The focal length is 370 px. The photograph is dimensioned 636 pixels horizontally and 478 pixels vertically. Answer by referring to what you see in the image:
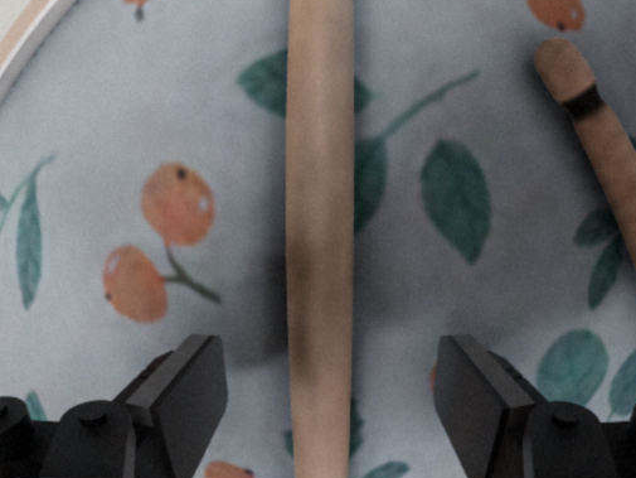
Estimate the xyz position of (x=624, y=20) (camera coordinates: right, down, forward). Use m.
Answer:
(0.112, -0.080, 0.086)

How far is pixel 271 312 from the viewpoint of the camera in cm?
10.2

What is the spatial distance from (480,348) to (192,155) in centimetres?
8.9

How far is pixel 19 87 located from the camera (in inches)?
3.80

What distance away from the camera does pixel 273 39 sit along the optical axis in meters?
0.093

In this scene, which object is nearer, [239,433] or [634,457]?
[634,457]

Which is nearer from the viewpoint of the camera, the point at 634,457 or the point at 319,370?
the point at 634,457

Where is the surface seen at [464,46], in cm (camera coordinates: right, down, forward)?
(4.2, -5.6, 9.1)

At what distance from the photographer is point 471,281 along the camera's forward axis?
0.100 meters

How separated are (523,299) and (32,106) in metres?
0.175

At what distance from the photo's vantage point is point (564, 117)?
0.303 feet

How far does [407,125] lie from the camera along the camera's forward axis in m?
0.095

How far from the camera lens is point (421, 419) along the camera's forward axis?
10.6cm

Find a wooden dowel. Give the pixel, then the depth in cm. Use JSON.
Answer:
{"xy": [321, 97], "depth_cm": 7.9}

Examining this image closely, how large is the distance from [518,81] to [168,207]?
0.357 feet

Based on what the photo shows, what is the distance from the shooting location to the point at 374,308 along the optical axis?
0.101 metres

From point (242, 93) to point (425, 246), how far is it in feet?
0.215
